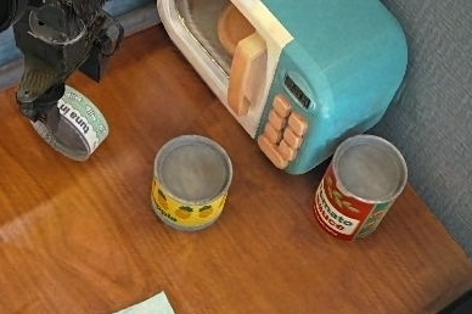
Query: Please work out how wide the red can near x=369, y=161 is. I need it in cm. Return JSON.
Result: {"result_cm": 6.2}
Query: Please, the length of the red can near x=369, y=161, in cm? Return JSON.
Result: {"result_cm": 10.2}
